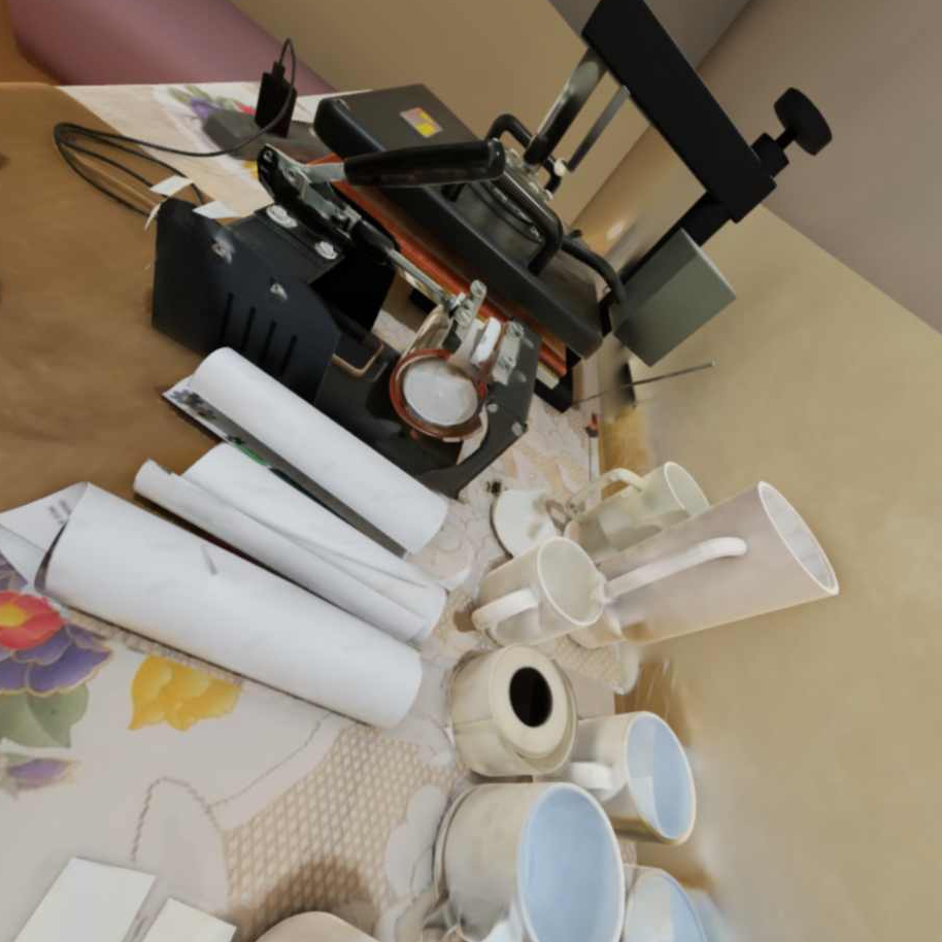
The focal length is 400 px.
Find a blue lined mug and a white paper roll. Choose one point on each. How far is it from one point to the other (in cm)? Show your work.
Blue lined mug: pixel (502, 880), depth: about 21.6 cm
White paper roll: pixel (226, 596), depth: about 23.1 cm
Gap in the image plane: about 21.9 cm
Depth gap = 23.1 - 21.6 = 1.5 cm
Total distance = sqrt(gap in the image plane^2 + depth gap^2) = sqrt(21.9^2 + 1.5^2) = 22.0 cm
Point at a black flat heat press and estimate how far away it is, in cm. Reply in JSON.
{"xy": [490, 239], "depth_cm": 45.0}
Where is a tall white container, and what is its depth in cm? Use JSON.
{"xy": [653, 601], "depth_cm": 36.1}
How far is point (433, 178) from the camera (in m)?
0.299
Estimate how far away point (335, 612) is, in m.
0.266
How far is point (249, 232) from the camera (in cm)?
30.0
